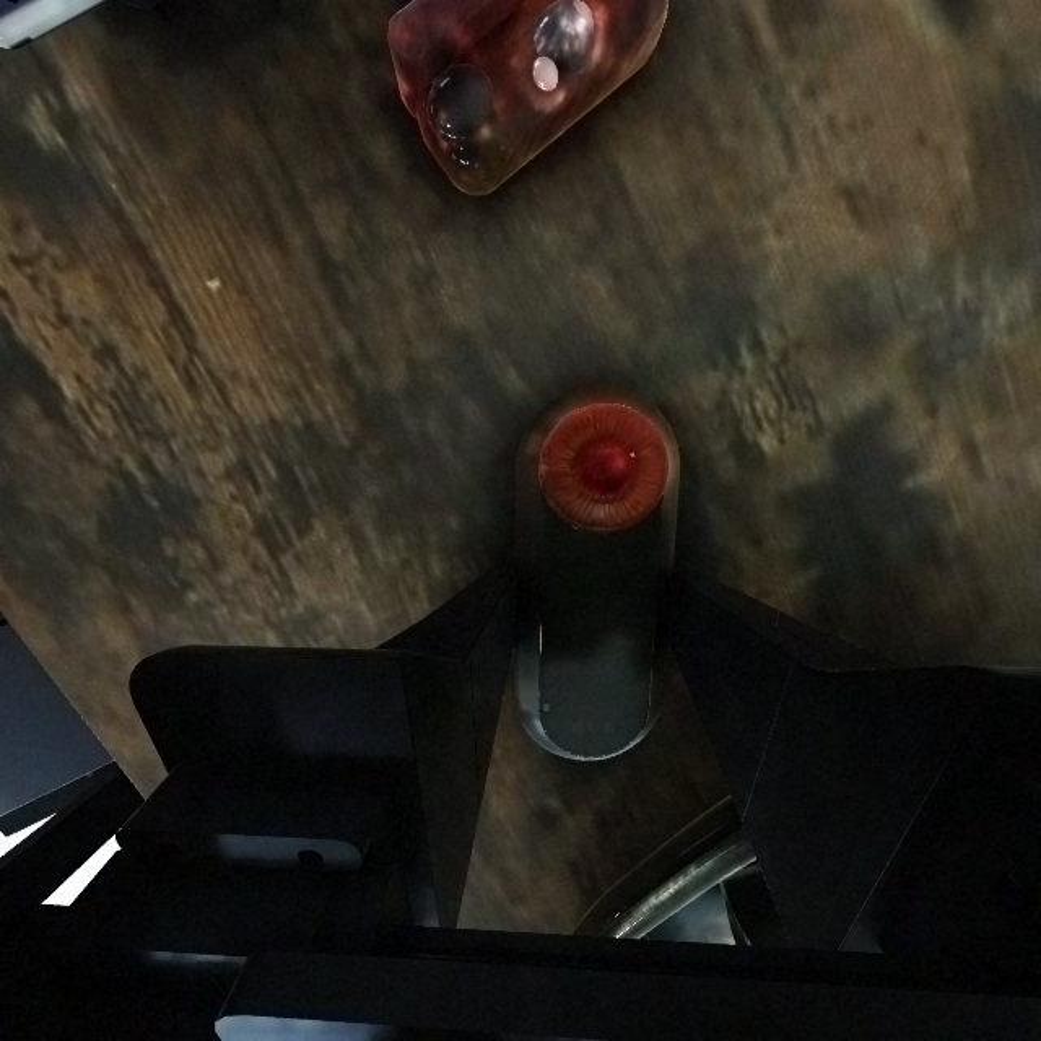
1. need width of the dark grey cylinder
around 0.038 metres
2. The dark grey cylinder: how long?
around 0.091 metres
